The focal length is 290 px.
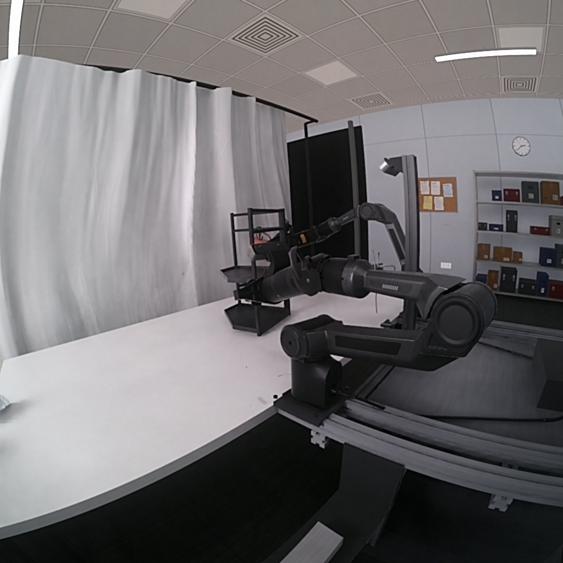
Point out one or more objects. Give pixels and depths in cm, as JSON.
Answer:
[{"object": "black rack", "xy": [235, 272], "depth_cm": 103.6}]

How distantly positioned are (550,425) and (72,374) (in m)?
1.12

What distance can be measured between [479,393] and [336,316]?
581mm

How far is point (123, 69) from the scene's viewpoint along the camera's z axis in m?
0.88

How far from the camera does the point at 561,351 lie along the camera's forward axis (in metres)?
0.44

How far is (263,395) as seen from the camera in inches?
21.96

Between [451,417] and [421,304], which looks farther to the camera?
[451,417]

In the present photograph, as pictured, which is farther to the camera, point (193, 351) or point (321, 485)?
point (321, 485)

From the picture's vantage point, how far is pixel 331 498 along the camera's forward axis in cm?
42.5

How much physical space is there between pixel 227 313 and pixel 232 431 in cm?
64.2

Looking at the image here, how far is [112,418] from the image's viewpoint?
456 millimetres

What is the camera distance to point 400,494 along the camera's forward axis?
20.82 inches

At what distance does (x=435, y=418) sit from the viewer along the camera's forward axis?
1.456 feet

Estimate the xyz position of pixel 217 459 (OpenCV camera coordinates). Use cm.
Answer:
(-31.3, 87.9, 120.0)

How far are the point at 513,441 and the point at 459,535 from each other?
0.40m

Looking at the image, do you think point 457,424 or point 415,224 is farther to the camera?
point 415,224

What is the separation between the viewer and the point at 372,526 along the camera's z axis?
13.72 inches

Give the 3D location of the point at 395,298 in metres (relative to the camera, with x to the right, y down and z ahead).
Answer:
(0.488, 0.075, 1.165)
